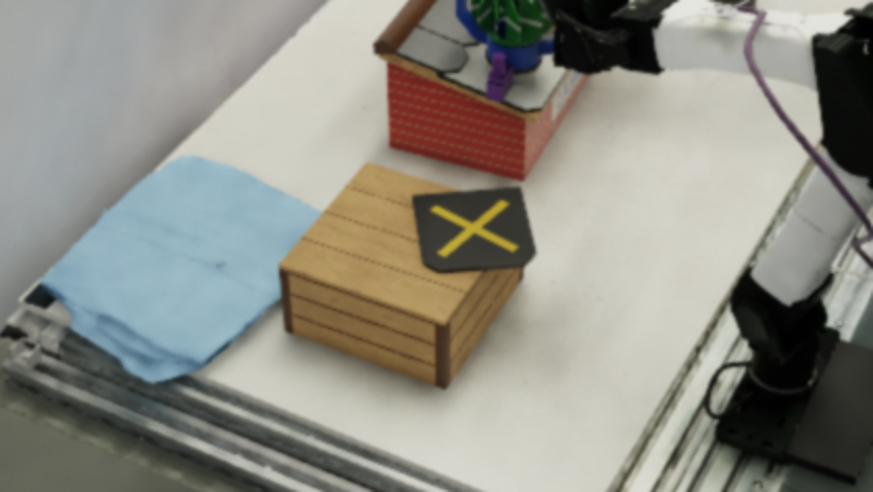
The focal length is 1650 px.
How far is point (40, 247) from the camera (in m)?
2.00
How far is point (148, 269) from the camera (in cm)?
191.5
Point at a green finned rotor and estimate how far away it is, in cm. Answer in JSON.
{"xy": [521, 23], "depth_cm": 190.8}
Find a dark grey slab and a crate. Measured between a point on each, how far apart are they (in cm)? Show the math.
Dark grey slab: at (444, 242), depth ≈ 178.3 cm
Crate: at (384, 284), depth ≈ 174.7 cm
Difference in the image plane ≈ 8.1 cm
Depth difference = 178.3 - 174.7 = 3.6 cm
Straight-line distance = √(difference in the image plane² + depth difference²) = √(8.1² + 3.6²) = 8.9 cm
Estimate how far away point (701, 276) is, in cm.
186.1
